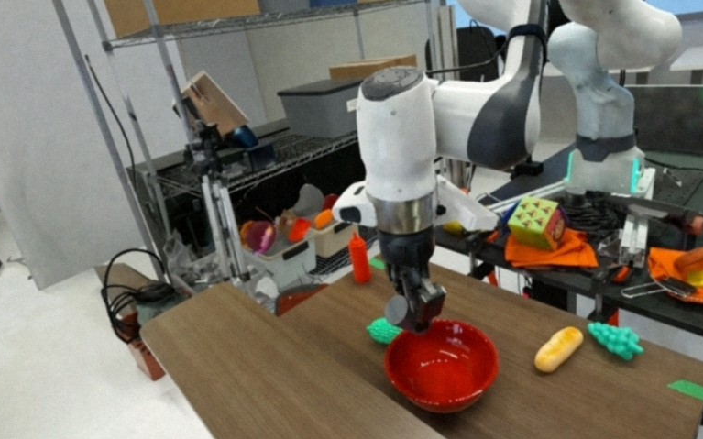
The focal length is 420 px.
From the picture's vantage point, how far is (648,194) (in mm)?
927

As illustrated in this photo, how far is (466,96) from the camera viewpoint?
0.457 m

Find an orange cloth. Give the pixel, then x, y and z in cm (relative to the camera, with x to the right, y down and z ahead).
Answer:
(664, 265), at (54.7, 8.0, 71.4)

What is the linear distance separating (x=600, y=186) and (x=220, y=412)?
2.893ft

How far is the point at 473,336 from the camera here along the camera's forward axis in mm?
640

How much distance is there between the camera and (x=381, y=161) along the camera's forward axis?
0.446 metres

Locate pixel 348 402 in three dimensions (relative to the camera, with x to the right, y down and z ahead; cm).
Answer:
(-0.2, 19.7, 46.5)

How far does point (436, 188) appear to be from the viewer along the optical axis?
489mm

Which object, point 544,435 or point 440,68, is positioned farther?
point 440,68

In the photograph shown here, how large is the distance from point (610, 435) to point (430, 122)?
1.441ft

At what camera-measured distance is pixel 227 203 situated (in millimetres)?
1495

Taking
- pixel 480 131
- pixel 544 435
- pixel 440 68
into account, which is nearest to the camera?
pixel 480 131

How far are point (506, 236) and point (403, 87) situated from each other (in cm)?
63.0

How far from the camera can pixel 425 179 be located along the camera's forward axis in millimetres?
465

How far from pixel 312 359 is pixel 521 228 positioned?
50.8cm

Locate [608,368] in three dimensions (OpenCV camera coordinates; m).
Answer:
(0.368, 0.213, 0.597)

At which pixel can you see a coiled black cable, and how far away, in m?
(610,215), 0.898 m

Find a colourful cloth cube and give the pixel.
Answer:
[529,221]

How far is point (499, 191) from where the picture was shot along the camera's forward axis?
120.1cm

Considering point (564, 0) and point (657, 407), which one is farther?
point (564, 0)

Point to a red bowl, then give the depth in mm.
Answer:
(453,350), 663 mm
